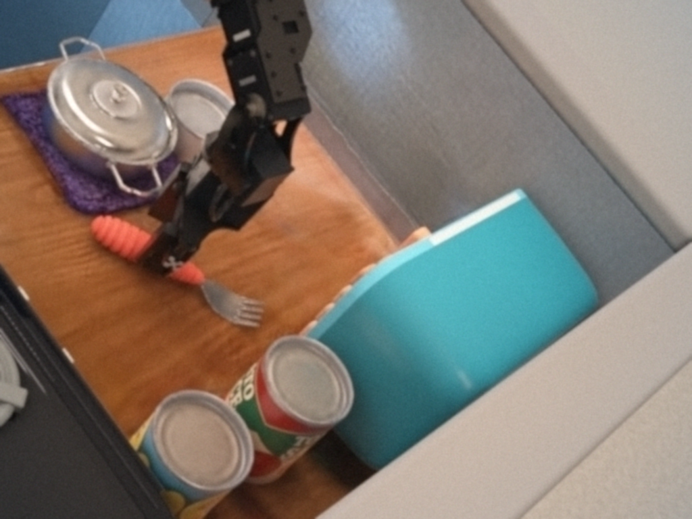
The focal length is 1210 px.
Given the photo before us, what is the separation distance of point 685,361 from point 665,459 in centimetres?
169.5

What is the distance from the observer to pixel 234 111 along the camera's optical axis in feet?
2.48

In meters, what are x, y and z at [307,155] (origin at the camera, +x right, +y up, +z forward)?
(-0.034, 0.091, 1.057)

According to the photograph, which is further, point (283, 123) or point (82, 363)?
point (283, 123)

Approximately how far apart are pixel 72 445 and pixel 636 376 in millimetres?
332

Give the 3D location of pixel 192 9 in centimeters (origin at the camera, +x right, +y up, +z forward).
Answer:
(-14.3, 23.2, 112.3)

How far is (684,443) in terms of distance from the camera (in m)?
2.42

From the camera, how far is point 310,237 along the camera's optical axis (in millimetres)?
995

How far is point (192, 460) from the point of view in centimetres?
73.6

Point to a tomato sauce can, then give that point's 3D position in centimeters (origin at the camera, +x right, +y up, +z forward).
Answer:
(303,399), at (-2.7, -8.9, 77.5)

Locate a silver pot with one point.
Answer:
(82, 153)

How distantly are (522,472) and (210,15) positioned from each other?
0.64m

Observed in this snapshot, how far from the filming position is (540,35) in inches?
37.23

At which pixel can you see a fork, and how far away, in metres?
(228, 301), 0.899 metres

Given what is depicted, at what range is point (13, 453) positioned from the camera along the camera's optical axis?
679 millimetres

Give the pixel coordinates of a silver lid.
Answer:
[128, 106]

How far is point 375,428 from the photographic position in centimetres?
83.4

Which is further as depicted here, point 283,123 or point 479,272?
point 283,123

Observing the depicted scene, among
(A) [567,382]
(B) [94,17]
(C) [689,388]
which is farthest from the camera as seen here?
(C) [689,388]

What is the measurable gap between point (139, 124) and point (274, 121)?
0.19 meters

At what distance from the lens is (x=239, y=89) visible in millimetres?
755
